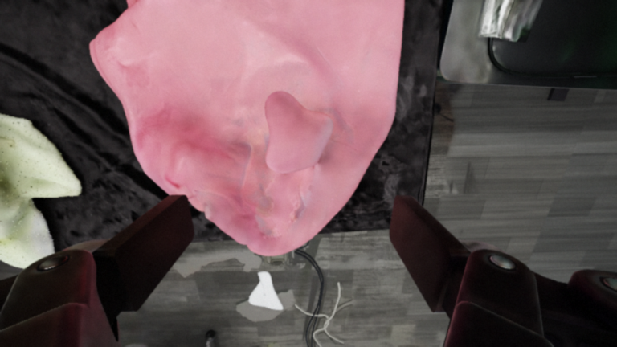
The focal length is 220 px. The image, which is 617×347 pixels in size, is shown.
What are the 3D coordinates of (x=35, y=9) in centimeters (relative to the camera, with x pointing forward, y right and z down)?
(18.3, -22.2, -13.4)

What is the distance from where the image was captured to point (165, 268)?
79mm

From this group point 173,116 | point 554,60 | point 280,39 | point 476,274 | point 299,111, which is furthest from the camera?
point 554,60

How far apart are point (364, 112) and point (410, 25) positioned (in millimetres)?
86

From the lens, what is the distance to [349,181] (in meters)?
0.18

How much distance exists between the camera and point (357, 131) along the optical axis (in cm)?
18.2

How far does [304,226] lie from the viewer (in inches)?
8.42

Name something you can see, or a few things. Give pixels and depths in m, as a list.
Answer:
- rope (337, 303): 1.496 m
- white rag (263, 295): 1.449 m

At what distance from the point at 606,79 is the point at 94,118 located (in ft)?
1.78

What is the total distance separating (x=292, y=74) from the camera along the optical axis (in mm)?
167

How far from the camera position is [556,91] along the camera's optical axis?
3.423ft

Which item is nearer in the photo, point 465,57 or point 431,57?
point 431,57

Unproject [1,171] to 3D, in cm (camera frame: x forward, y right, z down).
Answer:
(19.0, -25.9, -0.2)

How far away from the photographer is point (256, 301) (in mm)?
1477

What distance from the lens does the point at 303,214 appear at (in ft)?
0.69

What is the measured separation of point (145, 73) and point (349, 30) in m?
0.15

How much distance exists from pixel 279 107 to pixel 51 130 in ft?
0.83

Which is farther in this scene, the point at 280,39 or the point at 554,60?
the point at 554,60
